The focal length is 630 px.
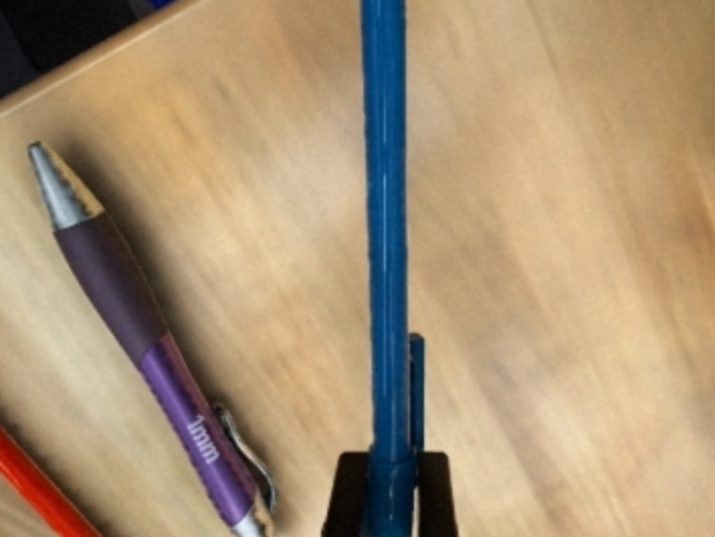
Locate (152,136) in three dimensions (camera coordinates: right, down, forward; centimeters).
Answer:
(-5.0, -3.3, 16.1)

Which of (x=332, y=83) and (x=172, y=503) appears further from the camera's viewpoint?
(x=172, y=503)

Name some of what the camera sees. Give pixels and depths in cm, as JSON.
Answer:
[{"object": "blue writing utensil", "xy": [386, 404], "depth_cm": 12.5}, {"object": "purple pen", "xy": [57, 190], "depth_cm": 15.5}]

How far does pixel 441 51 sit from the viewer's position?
148 mm

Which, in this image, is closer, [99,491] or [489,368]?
[489,368]

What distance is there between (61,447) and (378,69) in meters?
0.158

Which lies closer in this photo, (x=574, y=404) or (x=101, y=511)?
(x=574, y=404)

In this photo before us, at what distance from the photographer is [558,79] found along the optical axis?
149 mm

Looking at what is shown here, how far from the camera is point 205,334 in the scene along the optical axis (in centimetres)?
18.1

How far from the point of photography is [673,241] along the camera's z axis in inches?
6.36

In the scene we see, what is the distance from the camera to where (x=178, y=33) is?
15.1 centimetres

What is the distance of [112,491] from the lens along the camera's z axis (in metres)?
0.203

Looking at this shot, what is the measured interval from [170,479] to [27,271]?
0.246 ft

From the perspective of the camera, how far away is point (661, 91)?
0.485 feet

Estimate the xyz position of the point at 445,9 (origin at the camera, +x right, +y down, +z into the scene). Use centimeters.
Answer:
(2.1, -6.1, 14.5)

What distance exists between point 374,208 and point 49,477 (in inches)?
5.99

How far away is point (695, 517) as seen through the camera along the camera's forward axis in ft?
0.641

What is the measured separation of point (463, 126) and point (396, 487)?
0.087 meters
